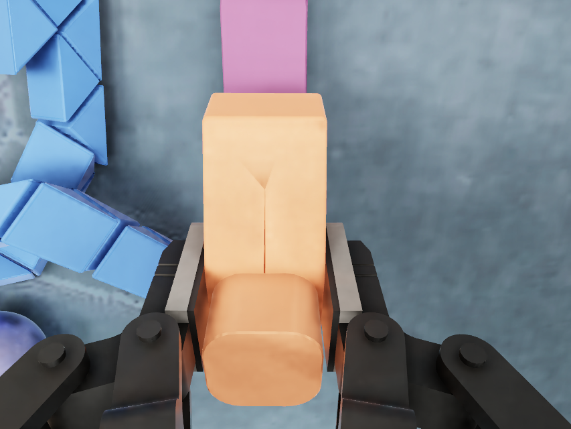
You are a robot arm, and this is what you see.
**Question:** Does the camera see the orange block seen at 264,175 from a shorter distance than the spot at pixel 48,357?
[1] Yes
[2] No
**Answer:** [2]

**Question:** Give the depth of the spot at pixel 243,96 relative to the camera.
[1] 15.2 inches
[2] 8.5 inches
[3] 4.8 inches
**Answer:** [3]

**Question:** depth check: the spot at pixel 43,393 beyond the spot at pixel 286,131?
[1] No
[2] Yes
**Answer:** [1]

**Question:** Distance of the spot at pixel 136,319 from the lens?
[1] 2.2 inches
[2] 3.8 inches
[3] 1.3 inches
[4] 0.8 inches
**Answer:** [2]

